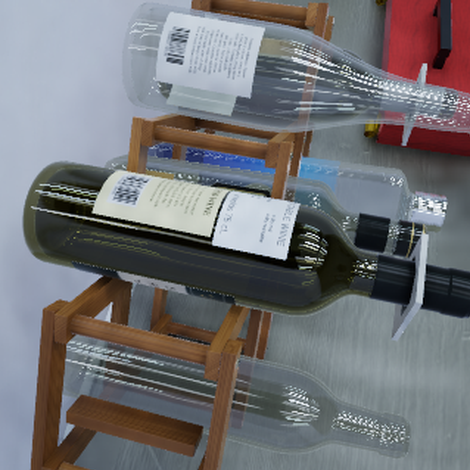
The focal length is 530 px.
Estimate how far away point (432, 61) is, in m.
0.678
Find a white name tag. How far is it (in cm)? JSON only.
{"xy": [400, 324], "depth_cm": 34.0}
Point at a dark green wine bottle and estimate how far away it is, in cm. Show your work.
Position in the image: (97, 217)
Endpoints: (23, 205), (413, 283)
Apparent span = √((413 − 23)² + (283 − 205)²) = 398 px
Actual span ≈ 25.2 cm
Depth = focal length × actual span ÷ apparent span = 530 × 25.2 ÷ 398 = 33.6 cm
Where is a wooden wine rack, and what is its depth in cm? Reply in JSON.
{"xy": [86, 417], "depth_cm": 33.4}
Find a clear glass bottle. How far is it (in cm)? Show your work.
Position in the image: (321, 78)
Endpoints: (306, 131), (321, 38)
Apparent span = √((321 − 306)² + (131 − 38)²) = 94 px
Actual span ≈ 7.0 cm
Depth = focal length × actual span ÷ apparent span = 530 × 7.0 ÷ 94 = 39.5 cm
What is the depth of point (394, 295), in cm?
32.7
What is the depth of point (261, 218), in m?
0.323
